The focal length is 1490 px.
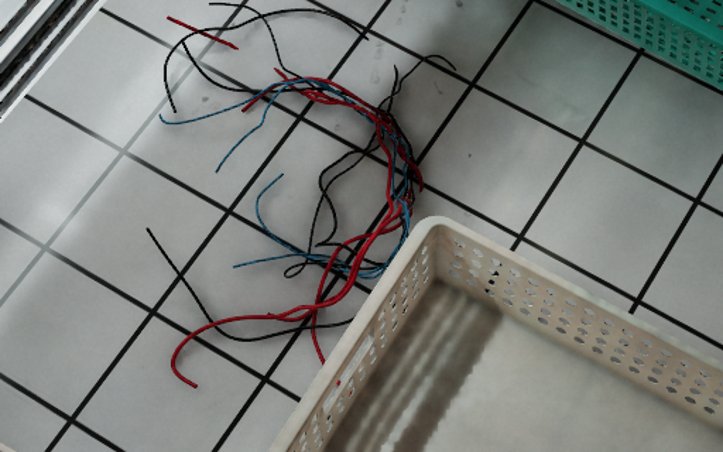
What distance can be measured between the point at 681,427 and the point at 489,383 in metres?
0.140

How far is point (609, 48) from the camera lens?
121.8 centimetres

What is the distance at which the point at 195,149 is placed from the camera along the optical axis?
117.3cm

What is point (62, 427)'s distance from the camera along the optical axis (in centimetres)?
106.7

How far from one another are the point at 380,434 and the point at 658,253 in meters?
0.257

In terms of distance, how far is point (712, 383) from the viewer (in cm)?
101.7

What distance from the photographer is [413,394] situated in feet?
3.522

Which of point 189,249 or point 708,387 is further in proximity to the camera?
point 189,249

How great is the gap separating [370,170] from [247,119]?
0.353 ft

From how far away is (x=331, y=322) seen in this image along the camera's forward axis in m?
1.105

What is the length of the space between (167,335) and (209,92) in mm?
212

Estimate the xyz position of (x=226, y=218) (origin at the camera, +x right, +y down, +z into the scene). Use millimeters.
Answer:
(-103, -6, 1145)

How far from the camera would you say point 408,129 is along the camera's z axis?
118.2cm

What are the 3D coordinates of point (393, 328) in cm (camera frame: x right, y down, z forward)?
(2.3, 7.6, 110.3)

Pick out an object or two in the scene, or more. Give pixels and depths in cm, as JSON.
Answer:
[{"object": "large white basket", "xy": [410, 393], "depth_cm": 107.4}]

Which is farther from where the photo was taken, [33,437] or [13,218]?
[13,218]

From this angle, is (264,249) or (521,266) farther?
(264,249)

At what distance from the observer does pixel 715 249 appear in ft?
3.721
